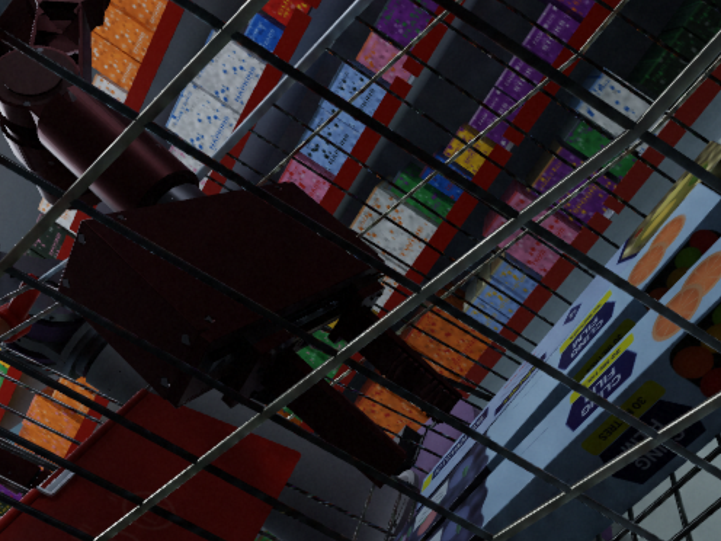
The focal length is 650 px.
Operator: Guess how far the spot at pixel [384, 44] is from the lens. Roughly is fine.
Robot: The spot at pixel [384, 44] sits about 181 cm away.
Operator: Guess how far the spot at pixel [577, 204] is from the lens. Roughly is fine.
Robot: The spot at pixel [577, 204] sits about 182 cm away.
Operator: Guess how far the spot at pixel [550, 191] is from the lens. Roughly is fine.
Robot: The spot at pixel [550, 191] sits about 15 cm away.
